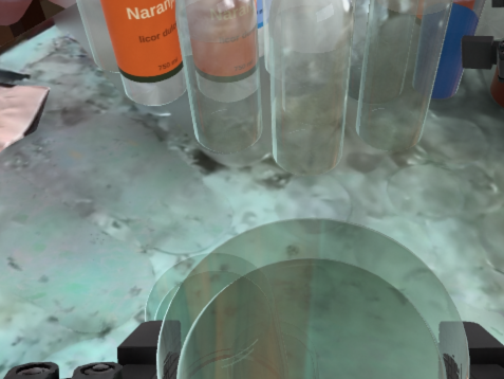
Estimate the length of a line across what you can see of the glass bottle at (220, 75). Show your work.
Physical size: about 6.9 cm
Edge pixels: (185, 77), (259, 73)
Size in the image = sqrt((259 - 185)^2 + (77 - 73)^2) = 74 px
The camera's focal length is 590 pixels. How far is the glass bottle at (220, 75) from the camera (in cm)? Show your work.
Depth = focal length * physical size / size in the image = 590 * 6.9 / 74 = 55.0 cm
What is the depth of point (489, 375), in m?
0.10
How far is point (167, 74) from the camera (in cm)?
61.6
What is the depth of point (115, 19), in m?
0.56
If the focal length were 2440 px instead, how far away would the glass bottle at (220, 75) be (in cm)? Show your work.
Depth = focal length * physical size / size in the image = 2440 * 6.9 / 74 = 227.5 cm
